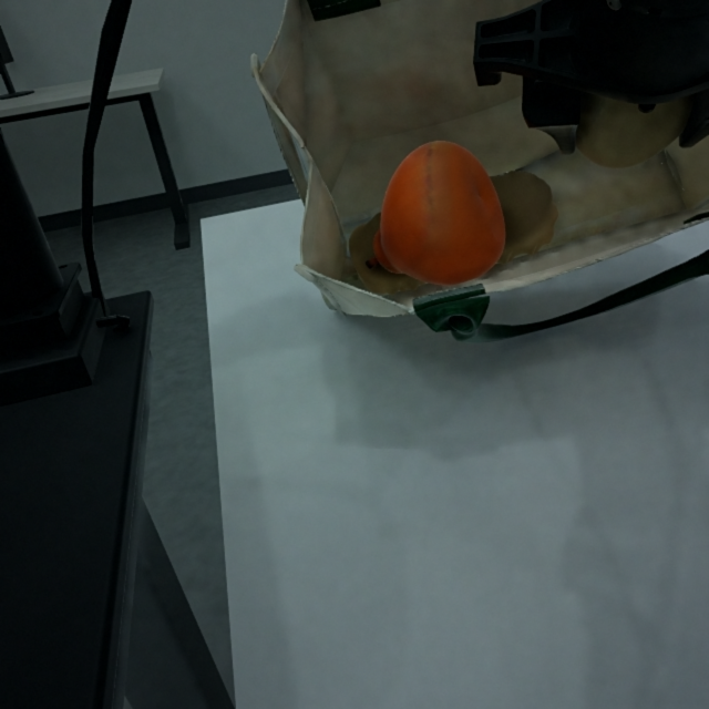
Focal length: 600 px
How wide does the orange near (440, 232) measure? 7.7 centimeters
